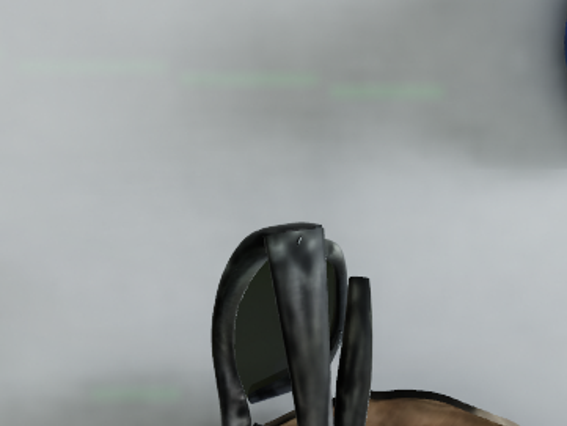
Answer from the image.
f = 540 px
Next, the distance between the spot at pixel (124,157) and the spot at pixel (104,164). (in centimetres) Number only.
0.9

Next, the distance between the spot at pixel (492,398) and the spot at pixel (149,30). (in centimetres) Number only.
21.6

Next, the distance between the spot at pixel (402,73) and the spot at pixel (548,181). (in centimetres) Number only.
7.7

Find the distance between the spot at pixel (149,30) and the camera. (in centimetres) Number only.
21.3

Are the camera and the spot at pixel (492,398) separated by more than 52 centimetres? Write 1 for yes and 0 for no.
0

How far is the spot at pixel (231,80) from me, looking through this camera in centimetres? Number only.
21.6

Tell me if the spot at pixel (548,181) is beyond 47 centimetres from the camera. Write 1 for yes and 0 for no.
0

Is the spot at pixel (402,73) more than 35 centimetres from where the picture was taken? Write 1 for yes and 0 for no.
0

